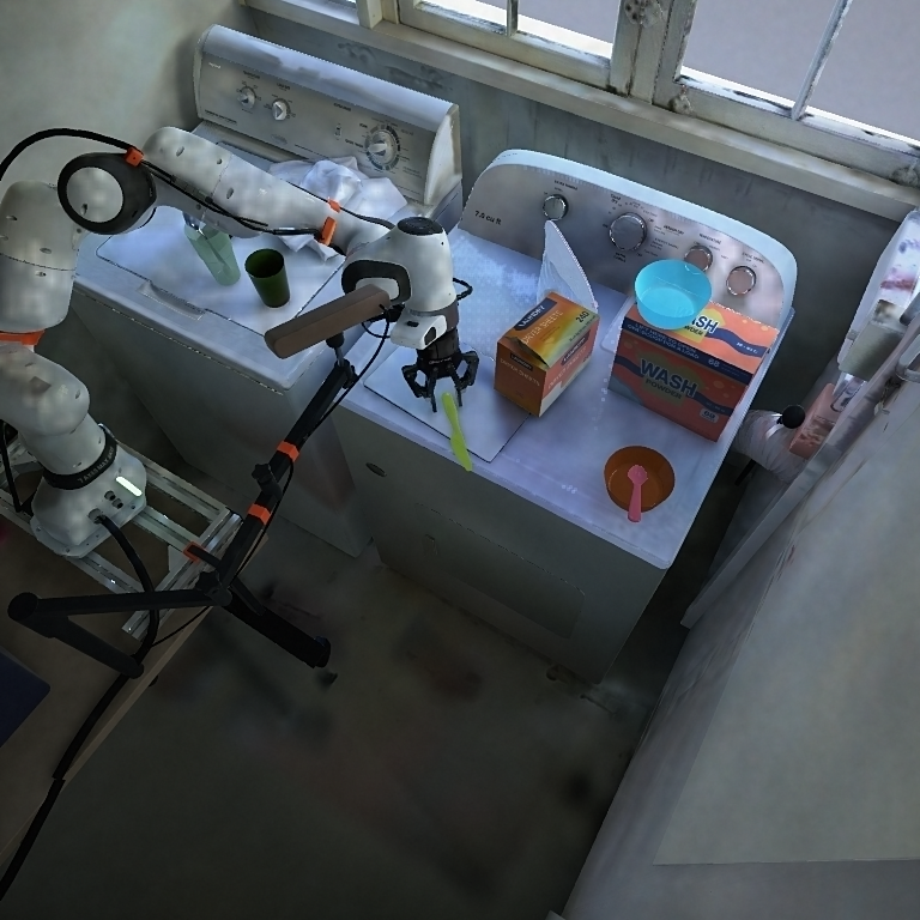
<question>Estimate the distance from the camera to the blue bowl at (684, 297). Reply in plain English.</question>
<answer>Somewhere near 119 cm.</answer>
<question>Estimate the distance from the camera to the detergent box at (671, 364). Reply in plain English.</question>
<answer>Somewhere near 121 cm.</answer>
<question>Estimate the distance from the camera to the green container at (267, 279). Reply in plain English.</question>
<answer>Somewhere near 141 cm.</answer>
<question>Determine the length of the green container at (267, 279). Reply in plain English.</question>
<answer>Roughly 12 cm.</answer>
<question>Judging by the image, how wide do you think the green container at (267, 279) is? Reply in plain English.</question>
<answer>The green container at (267, 279): about 7 cm.</answer>
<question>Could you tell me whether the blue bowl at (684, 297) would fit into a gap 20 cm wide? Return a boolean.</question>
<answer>true</answer>
